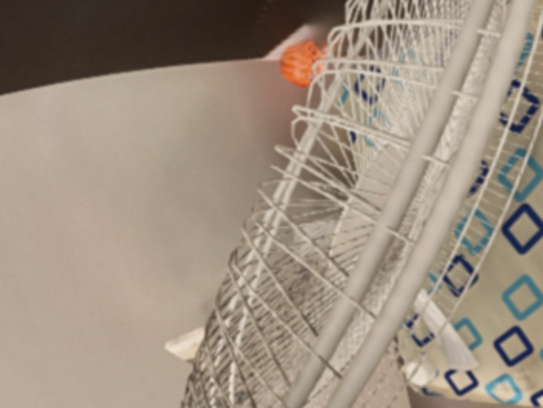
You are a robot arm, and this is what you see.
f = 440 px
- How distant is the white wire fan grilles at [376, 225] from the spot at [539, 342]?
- About 518 mm
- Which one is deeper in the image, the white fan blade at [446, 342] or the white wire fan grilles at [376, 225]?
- The white fan blade
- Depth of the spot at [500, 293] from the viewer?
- About 487 mm
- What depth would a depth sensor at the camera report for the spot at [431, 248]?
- About 57 mm
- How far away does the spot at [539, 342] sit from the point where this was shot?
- About 449 mm
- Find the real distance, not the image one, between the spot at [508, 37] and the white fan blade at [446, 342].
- About 579 mm
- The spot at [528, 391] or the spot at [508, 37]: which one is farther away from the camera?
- The spot at [528, 391]
